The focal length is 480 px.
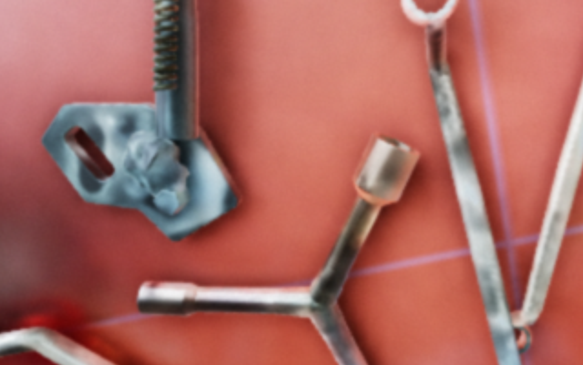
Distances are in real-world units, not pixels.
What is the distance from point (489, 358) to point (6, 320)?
9.30 inches

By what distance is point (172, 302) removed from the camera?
0.217m

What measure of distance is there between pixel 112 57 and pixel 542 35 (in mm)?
176

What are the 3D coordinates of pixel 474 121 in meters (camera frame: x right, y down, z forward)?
(0.078, -0.025, 0.193)

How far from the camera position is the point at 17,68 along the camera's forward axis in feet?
0.714

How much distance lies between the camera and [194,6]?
0.611 feet

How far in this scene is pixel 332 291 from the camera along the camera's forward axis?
0.205m

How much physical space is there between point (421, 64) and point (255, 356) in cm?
15.7

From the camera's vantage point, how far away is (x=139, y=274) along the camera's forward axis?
233 mm

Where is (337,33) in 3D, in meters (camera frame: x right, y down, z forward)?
(0.021, -0.059, 0.194)

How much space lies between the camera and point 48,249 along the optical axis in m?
0.236

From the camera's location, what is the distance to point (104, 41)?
0.686 feet

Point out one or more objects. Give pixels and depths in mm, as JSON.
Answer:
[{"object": "offset wrench", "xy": [487, 281], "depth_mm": 191}, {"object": "silver box end wrench", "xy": [547, 249], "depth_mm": 184}]

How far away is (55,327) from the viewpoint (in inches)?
9.70
